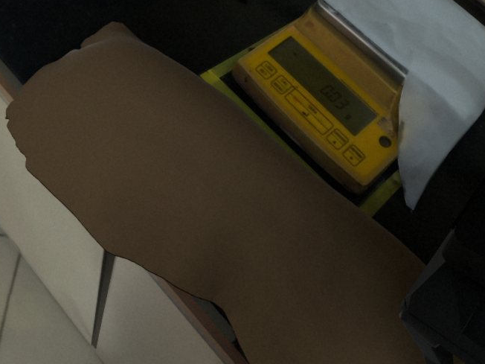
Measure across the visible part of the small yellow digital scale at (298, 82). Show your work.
True size ≈ 15.9 cm
Opposite edges: (275, 34), (397, 152)
Size in pixels = √((397 - 275)² + (152 - 34)²) = 170 px
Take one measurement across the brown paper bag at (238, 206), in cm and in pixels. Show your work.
True size ≈ 13.0 cm
Opposite edges: (173, 285), (286, 150)
Size in pixels = √((286 - 173)² + (285 - 150)²) = 176 px
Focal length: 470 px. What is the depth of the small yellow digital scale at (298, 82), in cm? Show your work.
Depth = focal length · true size / size in pixels = 470 · 15.9 / 170 = 44.0 cm
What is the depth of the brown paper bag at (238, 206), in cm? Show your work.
Depth = focal length · true size / size in pixels = 470 · 13.0 / 176 = 34.7 cm
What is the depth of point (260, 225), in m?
0.32
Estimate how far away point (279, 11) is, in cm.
53.2
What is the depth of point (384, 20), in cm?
44.6
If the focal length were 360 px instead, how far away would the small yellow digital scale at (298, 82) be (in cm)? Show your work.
Depth = focal length · true size / size in pixels = 360 · 15.9 / 170 = 33.7 cm
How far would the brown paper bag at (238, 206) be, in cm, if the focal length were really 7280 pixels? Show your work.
Depth = focal length · true size / size in pixels = 7280 · 13.0 / 176 = 537.7 cm
